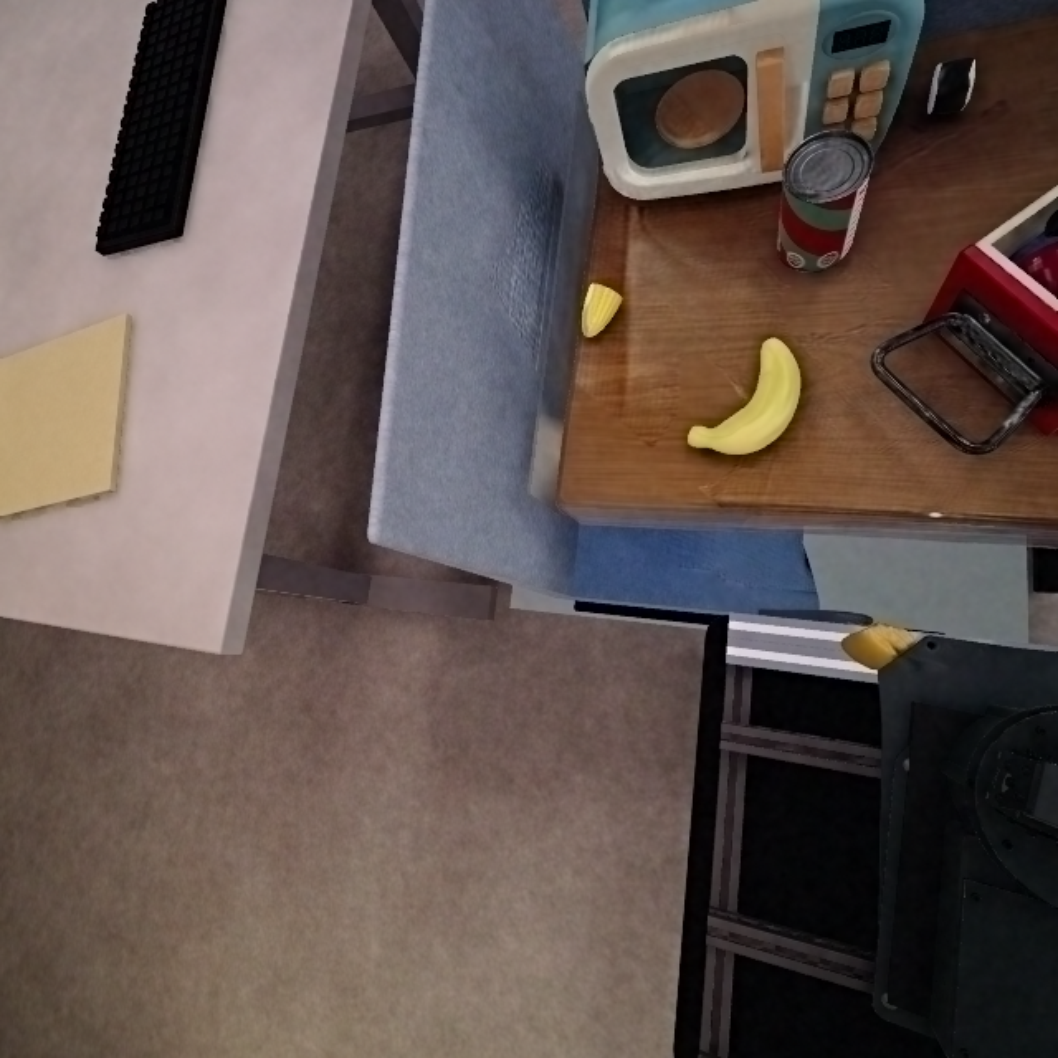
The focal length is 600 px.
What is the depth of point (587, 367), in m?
0.532
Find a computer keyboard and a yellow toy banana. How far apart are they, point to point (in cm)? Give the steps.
Computer keyboard: pixel (141, 214), depth ≈ 68.5 cm
Yellow toy banana: pixel (777, 389), depth ≈ 44.2 cm
Difference in the image plane ≈ 68.2 cm
Depth difference = 68.5 − 44.2 = 24.3 cm
Distance = √(difference in the image plane² + depth difference²) = √(68.2² + 24.3²) = 72.4 cm
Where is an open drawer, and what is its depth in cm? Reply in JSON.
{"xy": [1015, 352], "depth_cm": 37.5}
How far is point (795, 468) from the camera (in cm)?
45.4
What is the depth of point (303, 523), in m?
1.450
